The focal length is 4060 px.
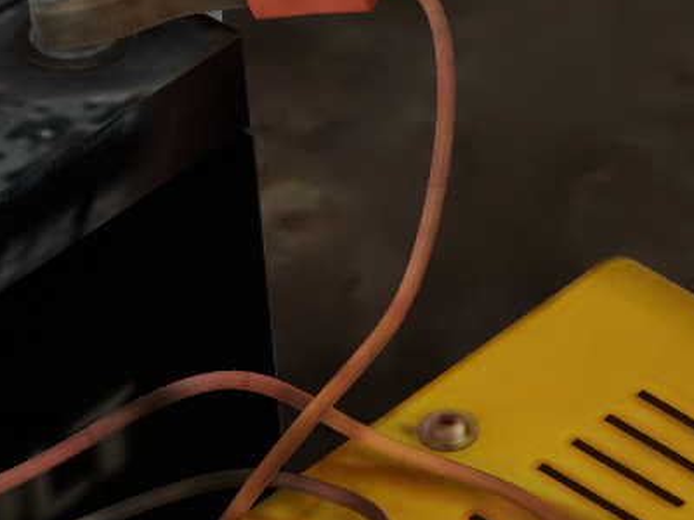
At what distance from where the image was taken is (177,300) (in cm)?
101.5

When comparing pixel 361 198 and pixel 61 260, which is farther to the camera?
pixel 361 198

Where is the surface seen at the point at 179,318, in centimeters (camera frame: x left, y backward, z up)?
(4.2, -101.9, -1.5)

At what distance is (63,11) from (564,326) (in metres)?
0.146

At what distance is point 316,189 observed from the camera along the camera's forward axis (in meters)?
1.328

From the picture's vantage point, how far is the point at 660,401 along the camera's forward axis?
0.907 metres

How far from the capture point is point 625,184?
1.320m

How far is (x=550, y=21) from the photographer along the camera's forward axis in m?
1.391

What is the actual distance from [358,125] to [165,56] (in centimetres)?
36.7

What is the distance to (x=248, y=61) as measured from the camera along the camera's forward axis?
1384 millimetres

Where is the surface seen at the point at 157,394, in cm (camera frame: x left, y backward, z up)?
(4.1, -87.9, -2.9)

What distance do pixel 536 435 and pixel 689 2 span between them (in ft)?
1.691

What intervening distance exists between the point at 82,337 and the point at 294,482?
4.82 inches

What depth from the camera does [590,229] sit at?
1.303m

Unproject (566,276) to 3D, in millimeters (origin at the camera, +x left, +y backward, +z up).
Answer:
(-70, -1286, -5)

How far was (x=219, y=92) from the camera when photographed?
0.996 m

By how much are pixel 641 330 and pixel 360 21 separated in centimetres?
48.5

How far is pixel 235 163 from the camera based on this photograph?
1009 mm

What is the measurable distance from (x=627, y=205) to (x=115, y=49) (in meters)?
0.357
